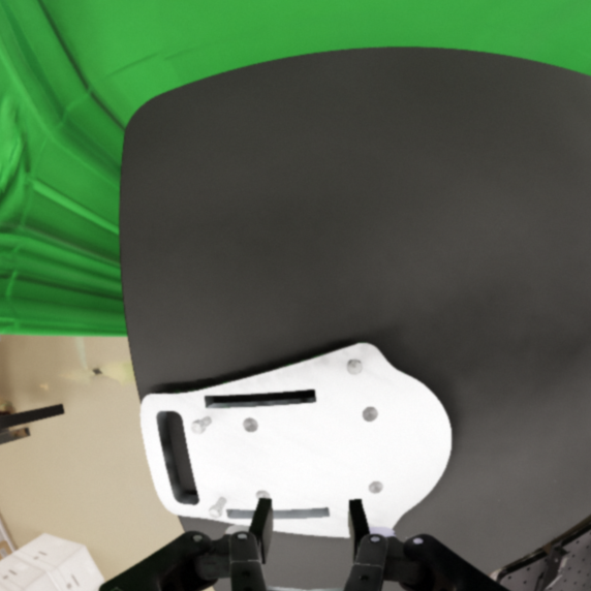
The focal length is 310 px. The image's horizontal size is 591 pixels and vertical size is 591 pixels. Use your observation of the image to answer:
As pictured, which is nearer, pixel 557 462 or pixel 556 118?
pixel 557 462

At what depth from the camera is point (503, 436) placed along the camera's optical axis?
23.2 cm

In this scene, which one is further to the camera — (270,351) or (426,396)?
(270,351)

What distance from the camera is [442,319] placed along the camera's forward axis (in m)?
0.254

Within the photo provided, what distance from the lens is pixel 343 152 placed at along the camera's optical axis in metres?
0.283

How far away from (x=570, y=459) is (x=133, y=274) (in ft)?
1.753

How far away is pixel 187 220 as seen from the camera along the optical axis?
28.9 cm

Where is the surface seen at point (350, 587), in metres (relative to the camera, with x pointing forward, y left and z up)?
(0.066, -0.015, -0.095)

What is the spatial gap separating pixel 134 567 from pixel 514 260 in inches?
14.23

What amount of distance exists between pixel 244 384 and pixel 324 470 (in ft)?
0.327

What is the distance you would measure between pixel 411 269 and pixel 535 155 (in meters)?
0.236

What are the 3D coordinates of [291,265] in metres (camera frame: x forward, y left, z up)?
(0.273, 0.003, 0.027)

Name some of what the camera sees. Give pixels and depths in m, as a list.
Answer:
- silver plate (362, 424): 0.230 m

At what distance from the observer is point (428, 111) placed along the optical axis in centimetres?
28.2

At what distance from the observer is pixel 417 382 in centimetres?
23.0

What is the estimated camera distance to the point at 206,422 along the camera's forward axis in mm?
231

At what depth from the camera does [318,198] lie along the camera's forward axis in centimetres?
27.9
